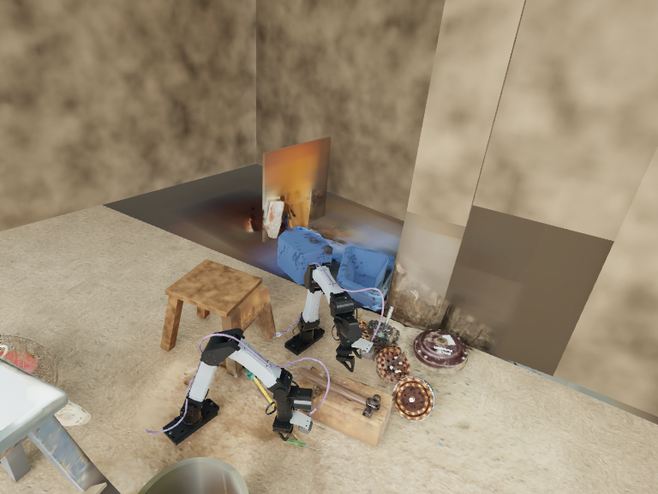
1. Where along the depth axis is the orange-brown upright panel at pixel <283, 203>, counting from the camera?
2.56 m.
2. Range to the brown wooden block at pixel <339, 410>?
1.60 m.
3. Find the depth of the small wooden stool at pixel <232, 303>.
1.75 m.
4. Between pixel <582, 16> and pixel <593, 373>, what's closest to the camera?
Pixel <582, 16>.
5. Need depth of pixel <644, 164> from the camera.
1.55 m.
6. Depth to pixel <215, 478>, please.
1.23 m.
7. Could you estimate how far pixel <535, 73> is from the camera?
1.59 m.
